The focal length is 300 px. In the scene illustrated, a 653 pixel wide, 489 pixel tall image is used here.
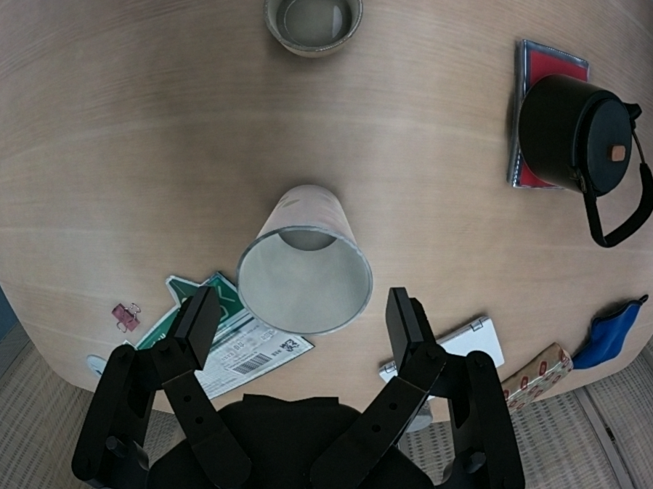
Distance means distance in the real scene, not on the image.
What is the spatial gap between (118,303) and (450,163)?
374 millimetres

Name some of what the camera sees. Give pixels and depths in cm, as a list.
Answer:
- small cup (318, 10): 15.3 cm
- blue cloth pouch (603, 336): 30.3 cm
- gold snack package (524, 379): 34.5 cm
- white paper cup (282, 267): 21.3 cm
- black teapot (542, 139): 15.9 cm
- pink binder clip (131, 324): 28.8 cm

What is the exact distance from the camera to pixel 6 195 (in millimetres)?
205

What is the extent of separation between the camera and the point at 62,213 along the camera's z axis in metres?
0.223

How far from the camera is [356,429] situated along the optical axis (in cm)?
6.9

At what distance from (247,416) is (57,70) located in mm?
314

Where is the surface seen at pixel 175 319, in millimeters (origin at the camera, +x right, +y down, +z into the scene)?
(-67, 33, 117)

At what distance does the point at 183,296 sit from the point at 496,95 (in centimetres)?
33.7

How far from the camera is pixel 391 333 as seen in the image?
132mm

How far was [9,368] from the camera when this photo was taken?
1.663ft

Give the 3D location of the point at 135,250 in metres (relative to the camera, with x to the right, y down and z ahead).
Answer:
(-0.187, 0.005, 0.247)

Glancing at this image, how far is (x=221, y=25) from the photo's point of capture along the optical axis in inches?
6.27

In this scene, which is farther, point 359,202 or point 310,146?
point 359,202

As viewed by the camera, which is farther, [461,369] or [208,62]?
[208,62]

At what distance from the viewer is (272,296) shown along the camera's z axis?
7.30 inches

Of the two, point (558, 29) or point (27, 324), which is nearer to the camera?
point (558, 29)

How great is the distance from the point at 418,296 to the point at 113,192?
306 millimetres

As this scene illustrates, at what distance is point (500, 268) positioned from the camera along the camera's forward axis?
0.265 m
